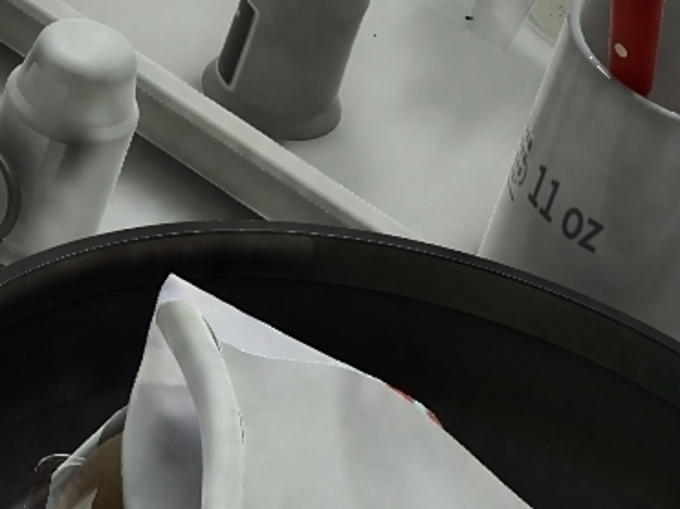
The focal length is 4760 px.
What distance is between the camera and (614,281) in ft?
4.61

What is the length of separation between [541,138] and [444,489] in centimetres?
20.6

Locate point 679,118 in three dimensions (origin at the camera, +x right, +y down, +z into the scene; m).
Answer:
(0.098, -0.039, 1.371)

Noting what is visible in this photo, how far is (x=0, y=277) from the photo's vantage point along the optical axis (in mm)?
1290

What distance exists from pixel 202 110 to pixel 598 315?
5.98 inches

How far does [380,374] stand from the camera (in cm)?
136.5

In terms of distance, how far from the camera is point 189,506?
1.19 m

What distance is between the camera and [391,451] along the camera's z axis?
1214mm

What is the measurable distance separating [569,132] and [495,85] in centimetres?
14.8

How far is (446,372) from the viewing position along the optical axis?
136.6cm

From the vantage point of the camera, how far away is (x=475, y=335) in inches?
53.70

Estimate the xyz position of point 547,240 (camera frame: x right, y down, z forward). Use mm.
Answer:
(61, -4, 1412)

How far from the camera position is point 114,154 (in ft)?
4.53

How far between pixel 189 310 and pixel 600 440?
0.21 metres

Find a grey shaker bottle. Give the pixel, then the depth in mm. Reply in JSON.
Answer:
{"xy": [305, 44], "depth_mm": 1463}
